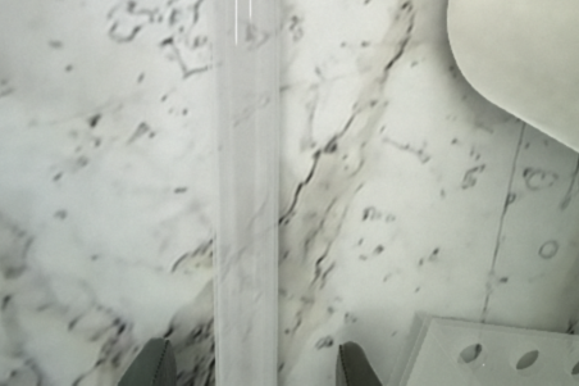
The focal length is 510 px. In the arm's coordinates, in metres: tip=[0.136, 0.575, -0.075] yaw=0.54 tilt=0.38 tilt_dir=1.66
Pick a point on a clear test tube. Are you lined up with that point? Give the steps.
Clear test tube: at (247, 205)
Going straight down, the gripper lands at: (246, 317)
Error right in the picture ≈ -0.001 m
Error up in the picture ≈ 0.037 m
Picture right, in the arm's axes = (cos(yaw), sin(yaw)) = (cos(0.54), sin(0.54)) = (0.858, 0.514)
Picture up, in the arm's axes = (-sin(yaw), cos(yaw)) = (-0.514, 0.858)
Move = error right * picture right + error up * picture up = -0.001 * (0.858, 0.514) + 0.037 * (-0.514, 0.858) = (-0.020, 0.031) m
New position = tip + move = (0.136, 0.575) + (-0.020, 0.031) = (0.116, 0.606) m
Length of the move = sqrt((-0.020)^2 + 0.031^2) = 0.037 m
Lined up (within 0.02 m)? 0.037 >= 0.02, so no
